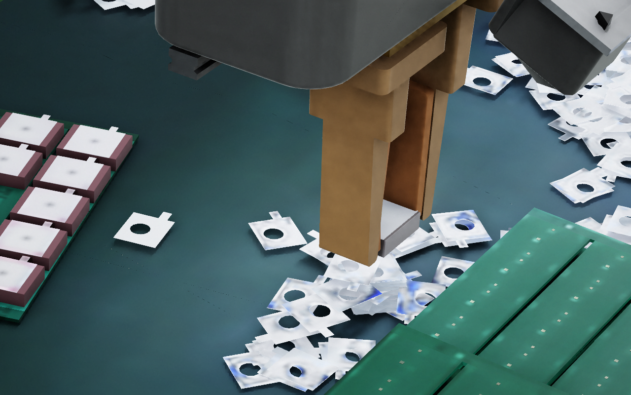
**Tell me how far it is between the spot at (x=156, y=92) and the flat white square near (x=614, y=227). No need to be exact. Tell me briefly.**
I'd say 17 centimeters.

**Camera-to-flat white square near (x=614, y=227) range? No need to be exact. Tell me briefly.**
Maybe 81 centimeters.

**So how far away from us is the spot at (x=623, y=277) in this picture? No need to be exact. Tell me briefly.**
The camera is 75 centimeters from the spot at (x=623, y=277).

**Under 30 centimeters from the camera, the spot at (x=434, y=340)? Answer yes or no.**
no

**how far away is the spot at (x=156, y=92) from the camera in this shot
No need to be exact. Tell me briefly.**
Close to 88 centimeters.

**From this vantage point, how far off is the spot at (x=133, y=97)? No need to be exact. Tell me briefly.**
Around 88 centimeters.

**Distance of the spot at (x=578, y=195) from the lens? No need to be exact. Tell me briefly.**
Maybe 83 centimeters.

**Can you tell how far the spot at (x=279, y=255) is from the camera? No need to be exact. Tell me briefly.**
About 80 centimeters from the camera.

